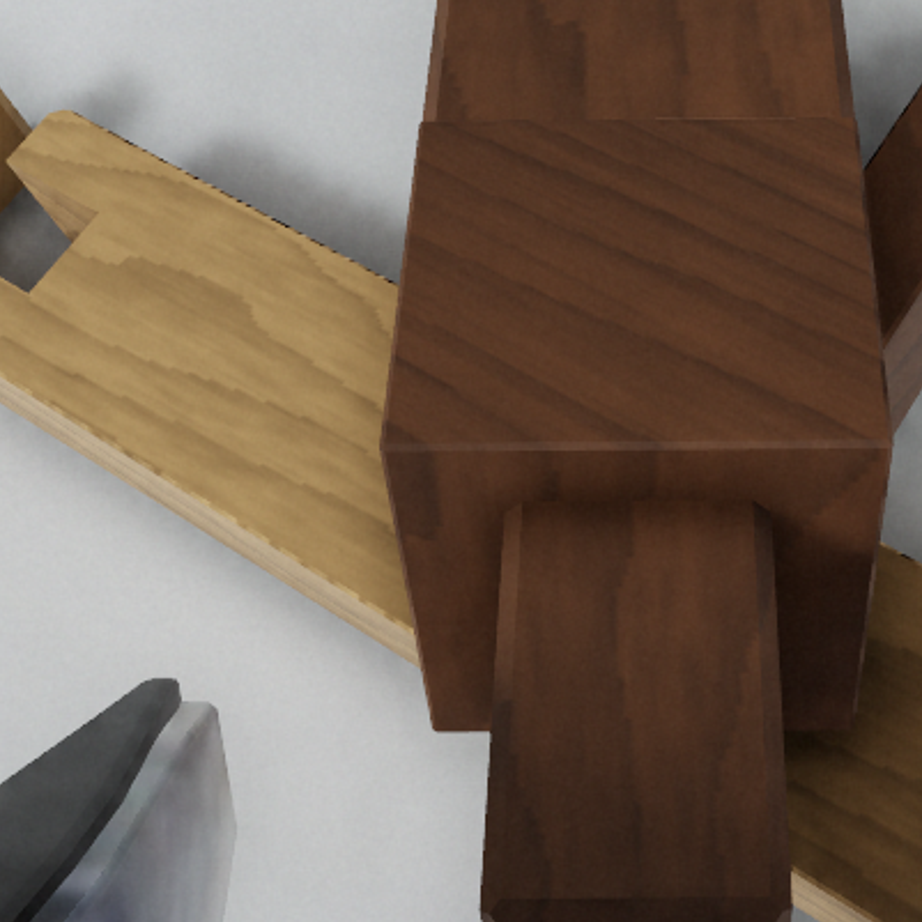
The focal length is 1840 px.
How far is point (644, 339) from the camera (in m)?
0.097
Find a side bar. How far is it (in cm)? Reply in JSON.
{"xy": [189, 277], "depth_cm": 14.2}
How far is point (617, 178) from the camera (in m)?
0.105
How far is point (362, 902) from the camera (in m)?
0.131
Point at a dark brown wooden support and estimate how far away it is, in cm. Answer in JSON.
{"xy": [580, 527], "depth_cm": 9.5}
